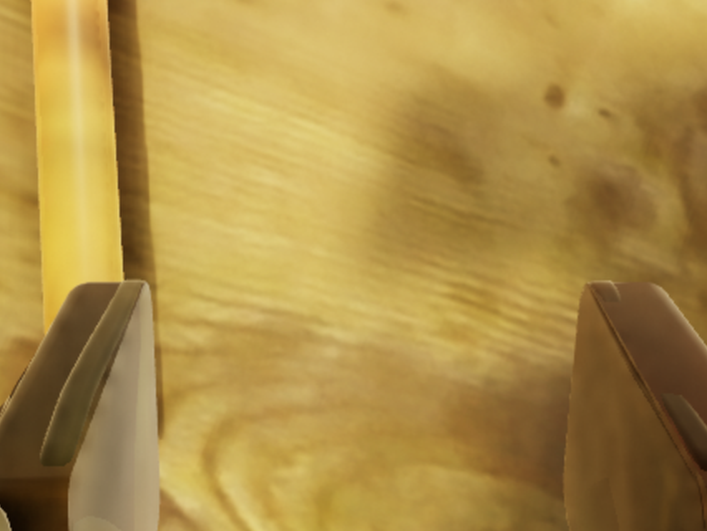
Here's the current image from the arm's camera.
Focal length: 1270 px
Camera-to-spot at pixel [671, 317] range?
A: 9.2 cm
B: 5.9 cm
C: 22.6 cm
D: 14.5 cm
A: 9.2 cm
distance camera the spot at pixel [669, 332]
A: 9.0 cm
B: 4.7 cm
A: 9.0 cm
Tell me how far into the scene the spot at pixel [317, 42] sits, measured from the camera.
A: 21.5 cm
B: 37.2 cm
A: 21.5 cm
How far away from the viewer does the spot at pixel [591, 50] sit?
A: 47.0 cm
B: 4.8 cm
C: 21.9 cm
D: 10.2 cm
C: 21.9 cm
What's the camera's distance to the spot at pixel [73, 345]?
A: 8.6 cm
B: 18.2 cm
A: 8.6 cm
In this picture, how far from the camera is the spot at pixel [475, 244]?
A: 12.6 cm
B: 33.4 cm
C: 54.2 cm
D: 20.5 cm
D: 20.5 cm
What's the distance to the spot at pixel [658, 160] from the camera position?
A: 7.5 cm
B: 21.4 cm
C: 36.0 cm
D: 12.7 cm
B: 21.4 cm
